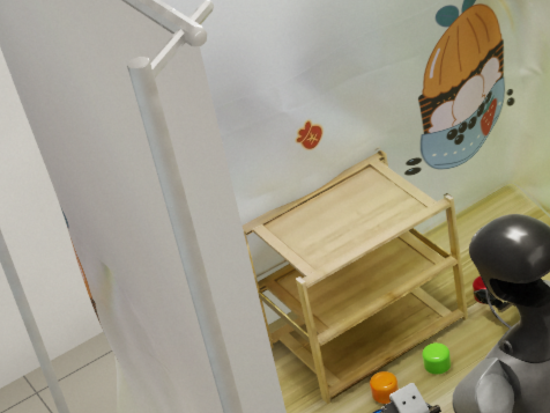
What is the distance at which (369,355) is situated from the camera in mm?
2464

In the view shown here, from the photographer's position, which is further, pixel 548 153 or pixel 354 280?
pixel 548 153

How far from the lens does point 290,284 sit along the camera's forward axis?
96.98 inches

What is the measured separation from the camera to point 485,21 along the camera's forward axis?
8.289 ft

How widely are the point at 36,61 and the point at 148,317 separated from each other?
43.3cm

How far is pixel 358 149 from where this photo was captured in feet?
8.159

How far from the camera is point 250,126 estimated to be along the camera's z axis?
2.293 meters

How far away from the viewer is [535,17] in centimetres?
249.3

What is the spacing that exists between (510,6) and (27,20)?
1162 mm

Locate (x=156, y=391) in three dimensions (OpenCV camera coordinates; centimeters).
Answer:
(-20.1, 31.4, 212.1)

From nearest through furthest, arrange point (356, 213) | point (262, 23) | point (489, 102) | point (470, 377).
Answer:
point (470, 377), point (262, 23), point (356, 213), point (489, 102)

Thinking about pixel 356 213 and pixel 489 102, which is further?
pixel 489 102

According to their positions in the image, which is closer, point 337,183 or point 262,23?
point 262,23

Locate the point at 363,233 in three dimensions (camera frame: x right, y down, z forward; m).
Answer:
(0.163, 0.049, 2.328)

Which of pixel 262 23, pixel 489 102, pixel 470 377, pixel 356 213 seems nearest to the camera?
pixel 470 377

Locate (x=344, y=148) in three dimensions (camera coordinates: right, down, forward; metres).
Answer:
(0.136, -0.113, 2.453)

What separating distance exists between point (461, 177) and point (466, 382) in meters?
0.835

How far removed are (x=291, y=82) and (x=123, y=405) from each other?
0.691m

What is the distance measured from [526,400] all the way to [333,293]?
58.6 cm

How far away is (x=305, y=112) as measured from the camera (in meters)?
2.334

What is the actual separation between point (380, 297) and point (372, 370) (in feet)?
0.495

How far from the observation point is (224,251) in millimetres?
1442

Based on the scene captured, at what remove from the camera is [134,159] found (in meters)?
1.576
